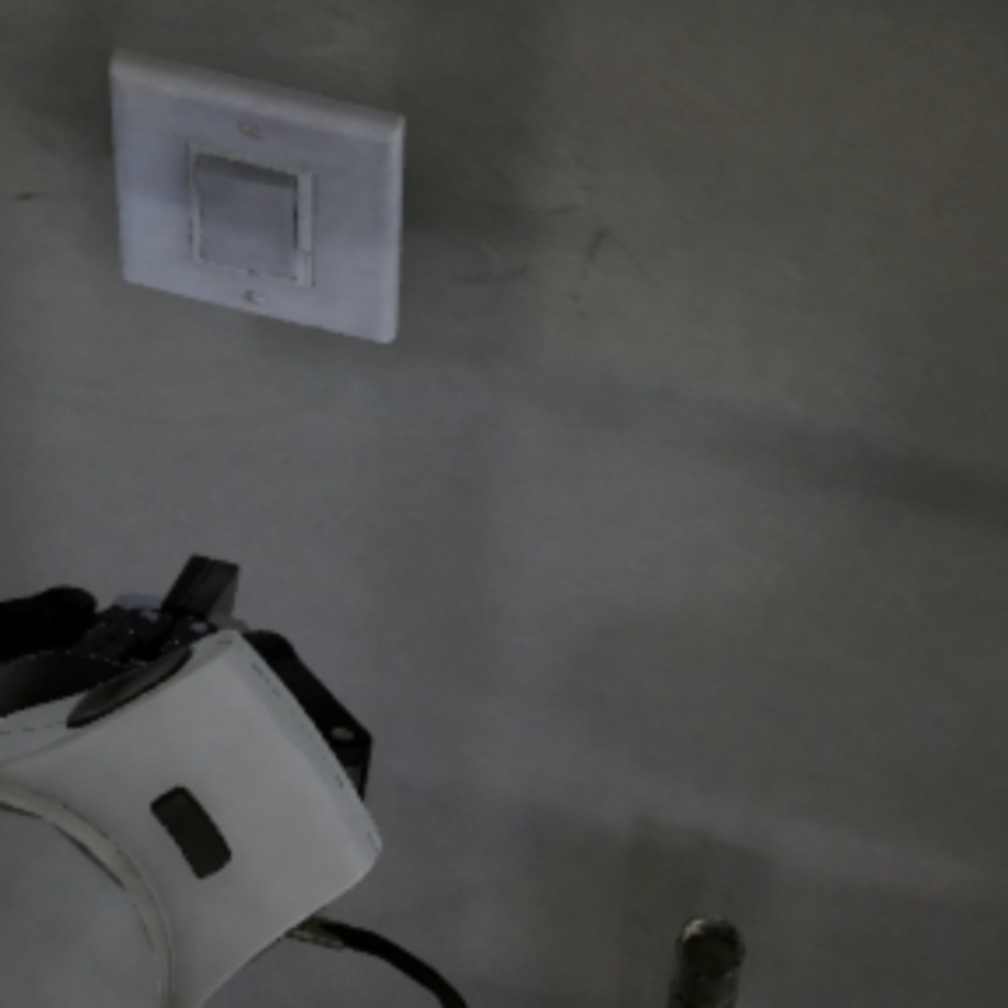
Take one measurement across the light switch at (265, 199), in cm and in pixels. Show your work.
Real size ≈ 7.9 cm
Endpoints: (115, 164), (401, 231)
Apparent size = √((401 − 115)² + (231 − 164)²) = 294 px
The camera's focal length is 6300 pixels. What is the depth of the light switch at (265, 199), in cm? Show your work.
Depth = focal length × real size ÷ apparent size = 6300 × 7.9 ÷ 294 = 169.3 cm
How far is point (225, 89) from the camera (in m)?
1.64
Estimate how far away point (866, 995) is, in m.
2.09
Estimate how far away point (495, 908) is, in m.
2.11
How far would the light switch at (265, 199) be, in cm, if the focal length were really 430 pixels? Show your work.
Depth = focal length × real size ÷ apparent size = 430 × 7.9 ÷ 294 = 11.6 cm
